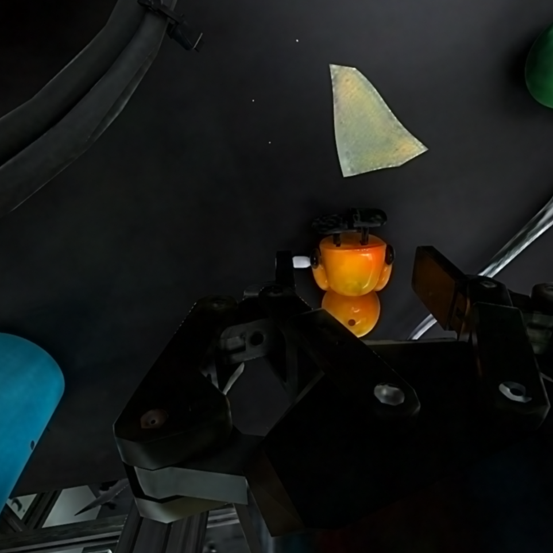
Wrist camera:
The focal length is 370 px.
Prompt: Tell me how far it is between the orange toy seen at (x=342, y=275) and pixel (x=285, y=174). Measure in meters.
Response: Somewhere around 0.055 meters.

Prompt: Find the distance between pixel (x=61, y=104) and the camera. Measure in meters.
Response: I'd say 0.060 meters.

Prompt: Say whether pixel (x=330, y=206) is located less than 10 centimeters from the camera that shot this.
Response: no

